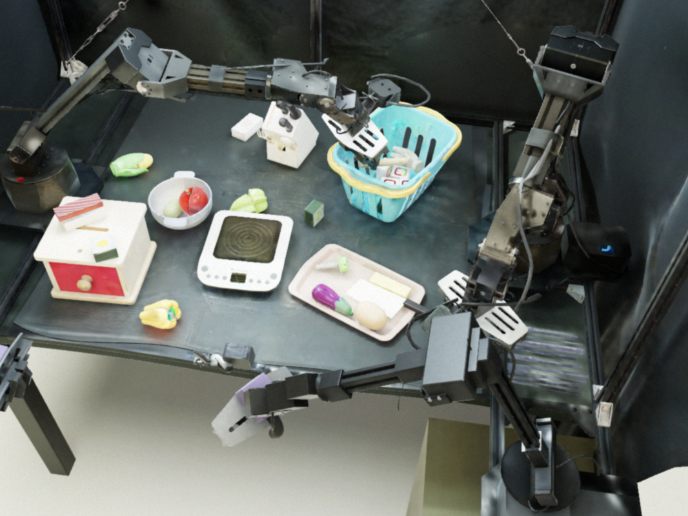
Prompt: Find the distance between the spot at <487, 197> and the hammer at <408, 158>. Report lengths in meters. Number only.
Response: 0.19

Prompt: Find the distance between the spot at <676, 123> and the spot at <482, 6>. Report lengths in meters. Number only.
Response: 0.49

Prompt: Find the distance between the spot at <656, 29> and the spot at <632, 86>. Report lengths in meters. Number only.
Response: 0.12

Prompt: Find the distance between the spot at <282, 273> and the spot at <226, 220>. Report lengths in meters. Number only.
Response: 0.16

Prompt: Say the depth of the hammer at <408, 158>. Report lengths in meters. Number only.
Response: 1.46

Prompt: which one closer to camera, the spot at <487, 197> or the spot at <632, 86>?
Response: spot at <632, 86>

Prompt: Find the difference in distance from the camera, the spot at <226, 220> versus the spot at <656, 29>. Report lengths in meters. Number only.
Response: 0.18

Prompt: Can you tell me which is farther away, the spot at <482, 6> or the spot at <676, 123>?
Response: spot at <482, 6>

